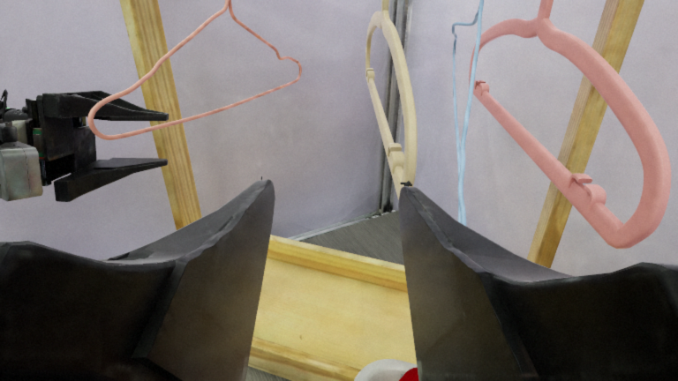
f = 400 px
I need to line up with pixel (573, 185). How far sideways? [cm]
17.3 cm right
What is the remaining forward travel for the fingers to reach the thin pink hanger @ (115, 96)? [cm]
17.0 cm
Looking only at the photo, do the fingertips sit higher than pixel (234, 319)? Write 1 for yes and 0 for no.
1
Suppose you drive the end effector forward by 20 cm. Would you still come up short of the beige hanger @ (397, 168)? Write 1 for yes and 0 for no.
0
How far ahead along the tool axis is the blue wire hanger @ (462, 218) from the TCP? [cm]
4.8 cm
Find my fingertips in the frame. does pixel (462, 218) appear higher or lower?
lower
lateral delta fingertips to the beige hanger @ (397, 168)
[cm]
4.3 cm right
